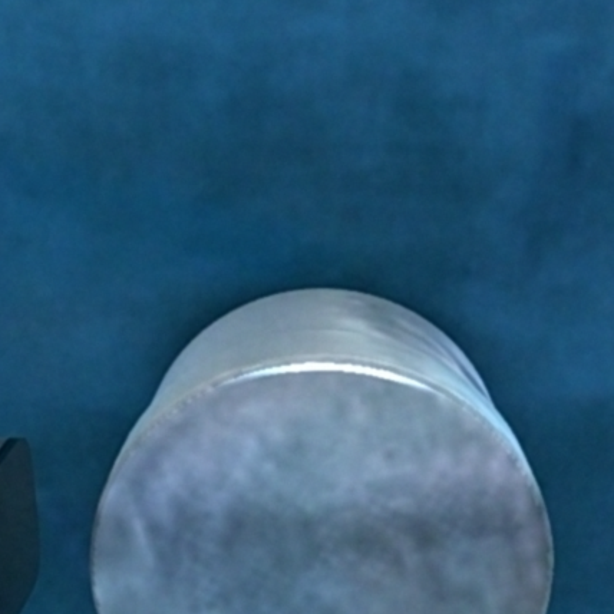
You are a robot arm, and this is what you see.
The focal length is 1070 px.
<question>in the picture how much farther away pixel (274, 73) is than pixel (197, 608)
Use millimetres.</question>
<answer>Around 22 mm, I think.</answer>
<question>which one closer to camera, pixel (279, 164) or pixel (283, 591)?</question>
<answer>Pixel (283, 591) is the nearer one.</answer>
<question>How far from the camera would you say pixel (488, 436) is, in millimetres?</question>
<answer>Estimated at 126 mm.</answer>
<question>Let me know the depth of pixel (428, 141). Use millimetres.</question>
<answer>Looks like 157 mm.</answer>
